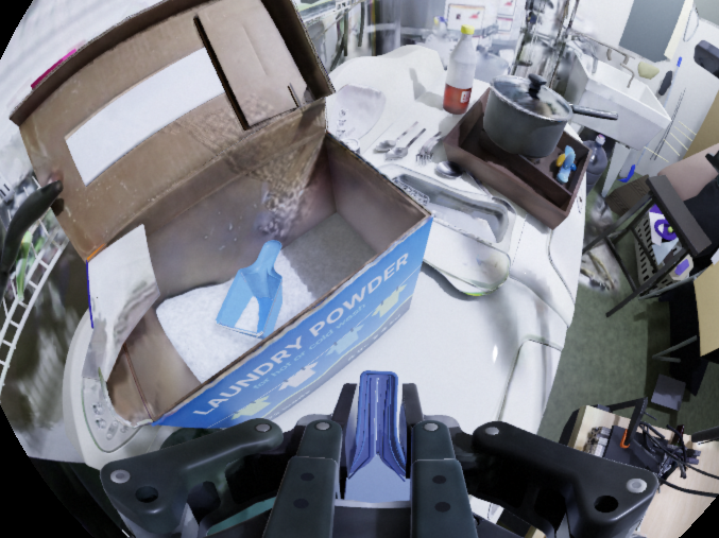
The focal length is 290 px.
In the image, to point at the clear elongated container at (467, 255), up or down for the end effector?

up

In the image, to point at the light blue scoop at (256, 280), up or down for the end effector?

up

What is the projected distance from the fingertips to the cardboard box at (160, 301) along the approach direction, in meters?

0.151 m

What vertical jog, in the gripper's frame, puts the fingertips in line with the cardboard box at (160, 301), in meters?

up: 0.009 m

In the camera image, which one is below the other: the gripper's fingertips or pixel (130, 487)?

pixel (130, 487)

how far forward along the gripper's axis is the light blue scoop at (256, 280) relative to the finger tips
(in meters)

0.205 m

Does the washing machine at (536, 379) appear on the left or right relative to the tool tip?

right

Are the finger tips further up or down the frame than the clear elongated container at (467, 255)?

down

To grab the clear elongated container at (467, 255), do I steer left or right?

right

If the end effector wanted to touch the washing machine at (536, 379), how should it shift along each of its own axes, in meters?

right: 0.256 m, down: 0.142 m, forward: 0.298 m

